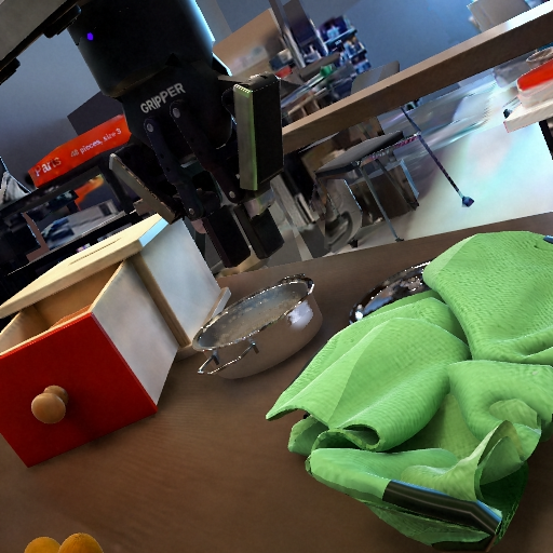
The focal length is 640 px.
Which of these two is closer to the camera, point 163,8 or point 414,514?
point 414,514

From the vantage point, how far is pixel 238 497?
0.304m

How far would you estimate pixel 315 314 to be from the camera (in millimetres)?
451

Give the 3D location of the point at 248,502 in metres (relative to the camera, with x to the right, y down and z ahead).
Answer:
(-0.013, 0.104, 0.296)

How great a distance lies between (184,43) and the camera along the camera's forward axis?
35.3 centimetres

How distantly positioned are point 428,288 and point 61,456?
0.293m

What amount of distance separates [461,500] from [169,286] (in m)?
0.408

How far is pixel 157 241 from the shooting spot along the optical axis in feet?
1.871

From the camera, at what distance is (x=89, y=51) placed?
35.8 centimetres

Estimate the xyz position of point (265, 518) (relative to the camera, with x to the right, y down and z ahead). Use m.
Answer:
(-0.005, 0.105, 0.278)

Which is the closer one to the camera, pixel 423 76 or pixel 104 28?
pixel 104 28

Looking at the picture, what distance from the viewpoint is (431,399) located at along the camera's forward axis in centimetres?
22.9

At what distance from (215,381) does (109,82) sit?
0.217 metres

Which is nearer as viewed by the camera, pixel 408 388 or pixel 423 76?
pixel 408 388

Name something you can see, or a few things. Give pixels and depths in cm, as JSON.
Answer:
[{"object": "silver pot", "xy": [295, 320], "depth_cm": 43.3}, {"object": "green cloth", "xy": [475, 381], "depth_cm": 22.5}]

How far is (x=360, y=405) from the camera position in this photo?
0.238 metres

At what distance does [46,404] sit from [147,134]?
195 mm

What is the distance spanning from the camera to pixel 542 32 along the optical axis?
1.127ft
